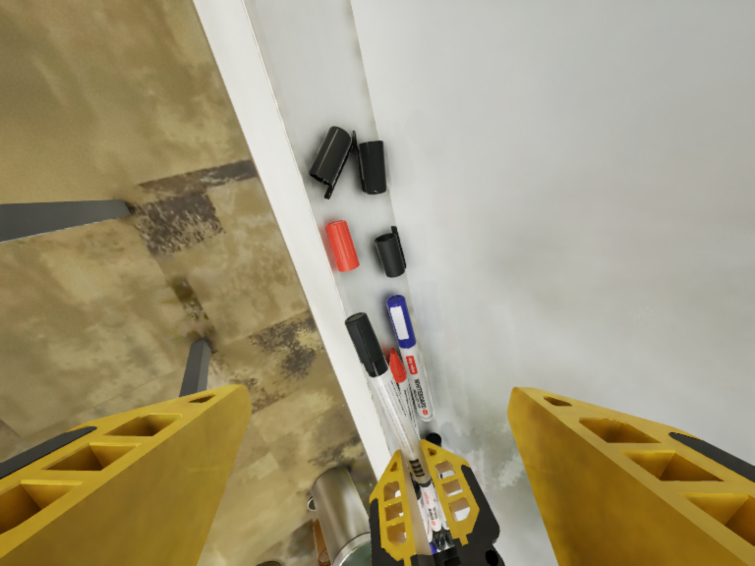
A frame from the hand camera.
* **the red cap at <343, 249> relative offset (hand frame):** Left by 2.4 centimetres, up by 2.1 centimetres and forward by 10.5 centimetres
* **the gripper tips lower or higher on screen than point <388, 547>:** Higher
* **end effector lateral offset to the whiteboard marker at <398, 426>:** Right by 1.4 centimetres
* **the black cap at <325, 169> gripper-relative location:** Left by 3.2 centimetres, up by 7.0 centimetres and forward by 10.5 centimetres
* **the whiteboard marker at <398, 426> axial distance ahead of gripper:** 6.4 centimetres
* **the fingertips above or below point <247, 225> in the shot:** Below
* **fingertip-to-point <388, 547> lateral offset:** Right by 0.6 centimetres
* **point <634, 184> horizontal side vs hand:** Right
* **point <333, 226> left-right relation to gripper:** Left
